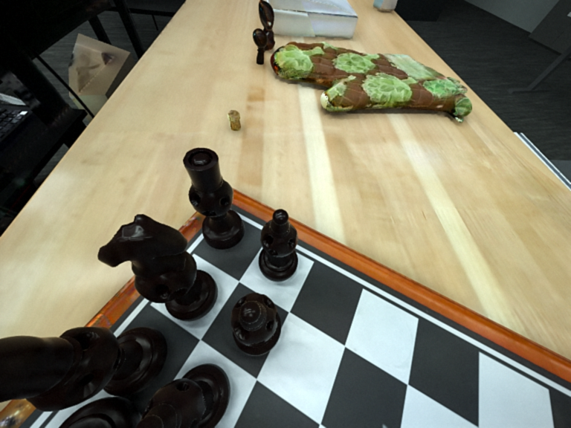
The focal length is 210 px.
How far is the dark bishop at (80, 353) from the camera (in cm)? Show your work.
Real size: about 2.5 cm
Edge pixels: (77, 327), (87, 399)
Size in pixels = sqrt((87 - 77)^2 + (399 - 327)^2) = 73 px
Distance from the camera = focal length * real size / size in pixels = 210 * 2.5 / 73 = 7.2 cm
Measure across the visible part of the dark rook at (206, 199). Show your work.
Real size: about 2.4 cm
Edge pixels: (192, 205), (233, 190)
Size in pixels = sqrt((233 - 192)^2 + (205 - 190)^2) = 44 px
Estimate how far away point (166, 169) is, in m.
0.219
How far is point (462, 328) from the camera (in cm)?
14.2
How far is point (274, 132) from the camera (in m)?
0.270
